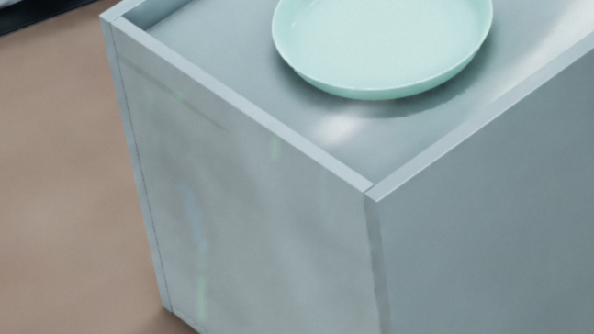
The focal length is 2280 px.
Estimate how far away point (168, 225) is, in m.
2.073
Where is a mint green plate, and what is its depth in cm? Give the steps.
Position in the image: (409, 2)
Edge pixels: (271, 24), (491, 24)
Span in pixels = 491 - 271 = 220 px
True span: about 18.4 cm
Distance = focal length * true span / span in pixels = 2280 * 18.4 / 220 = 190.7 cm
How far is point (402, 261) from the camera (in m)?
1.796
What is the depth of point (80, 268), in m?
2.244
